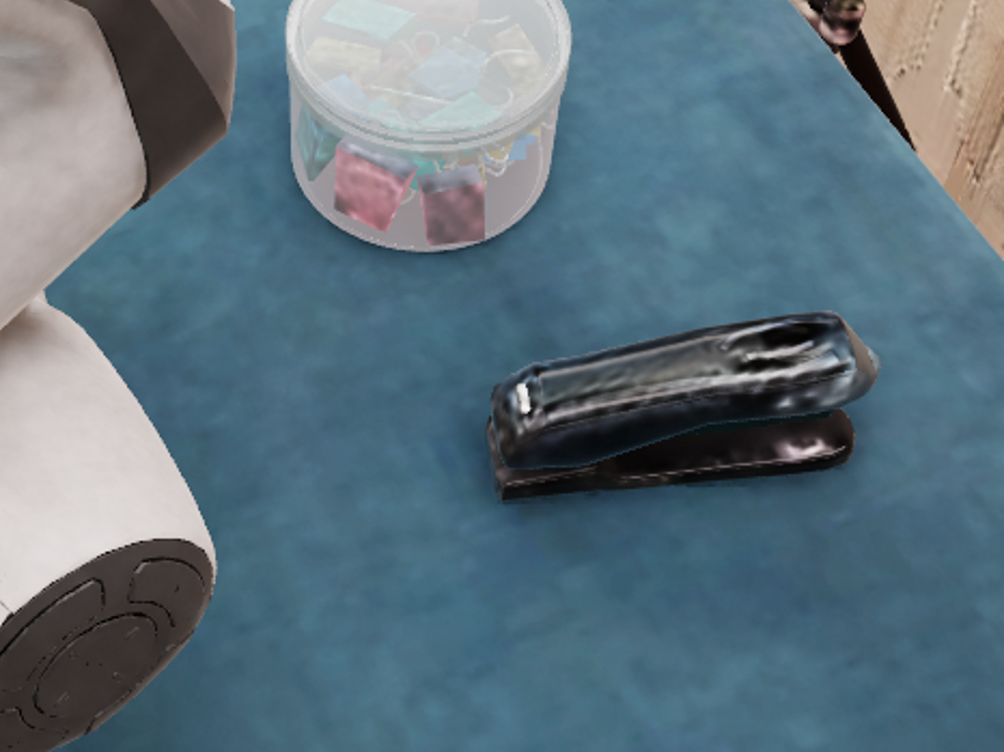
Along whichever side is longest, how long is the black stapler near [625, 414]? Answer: Approximately 4.8 in.
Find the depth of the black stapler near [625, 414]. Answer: Somewhere near 21.7 in.
